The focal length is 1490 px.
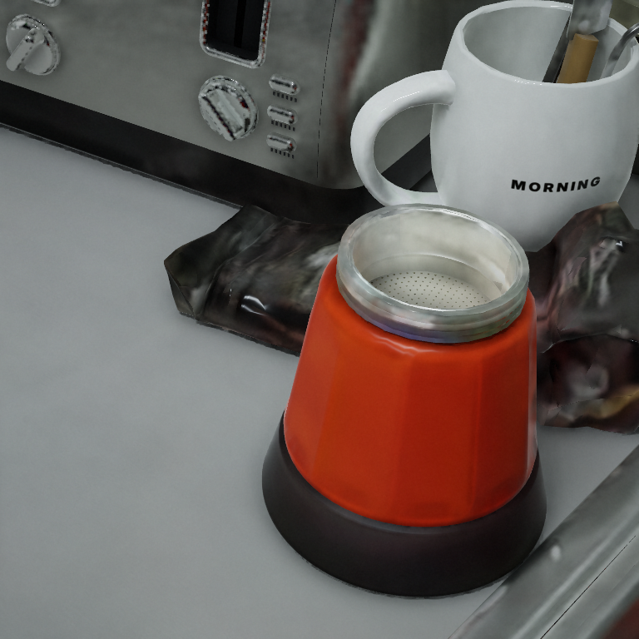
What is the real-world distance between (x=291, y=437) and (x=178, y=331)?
0.425 ft

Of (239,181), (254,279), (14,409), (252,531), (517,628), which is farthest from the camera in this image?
(239,181)

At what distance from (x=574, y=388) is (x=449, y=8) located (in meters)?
0.222

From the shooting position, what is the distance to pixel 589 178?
0.687 m

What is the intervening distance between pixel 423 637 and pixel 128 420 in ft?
0.547

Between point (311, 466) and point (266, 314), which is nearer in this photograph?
point (311, 466)

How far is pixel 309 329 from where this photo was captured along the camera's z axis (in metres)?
0.559

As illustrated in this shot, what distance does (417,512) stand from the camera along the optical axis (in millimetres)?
555

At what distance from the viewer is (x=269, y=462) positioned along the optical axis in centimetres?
60.4

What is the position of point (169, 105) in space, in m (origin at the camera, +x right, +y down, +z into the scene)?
(-0.076, -0.109, 0.755)

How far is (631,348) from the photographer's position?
624 mm

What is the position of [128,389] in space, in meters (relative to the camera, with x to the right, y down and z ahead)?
(-0.084, 0.031, 0.658)

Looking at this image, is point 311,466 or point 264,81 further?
point 264,81

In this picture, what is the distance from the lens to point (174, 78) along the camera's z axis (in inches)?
29.29

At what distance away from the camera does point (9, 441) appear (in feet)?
2.059

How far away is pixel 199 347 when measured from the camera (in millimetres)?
684

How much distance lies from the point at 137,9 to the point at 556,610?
36.0cm
